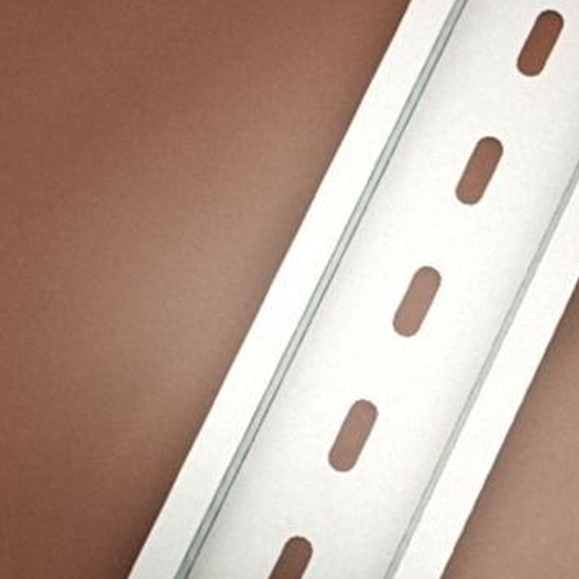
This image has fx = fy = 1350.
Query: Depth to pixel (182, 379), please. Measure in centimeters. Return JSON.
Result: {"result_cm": 18.1}
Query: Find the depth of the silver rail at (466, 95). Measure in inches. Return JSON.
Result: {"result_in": 7.3}
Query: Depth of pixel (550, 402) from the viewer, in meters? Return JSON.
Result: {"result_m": 0.178}
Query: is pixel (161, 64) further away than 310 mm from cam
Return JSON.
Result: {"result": false}
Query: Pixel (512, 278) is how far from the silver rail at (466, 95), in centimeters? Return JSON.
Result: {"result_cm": 2.6}
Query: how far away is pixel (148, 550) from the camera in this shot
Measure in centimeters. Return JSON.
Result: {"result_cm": 17.0}
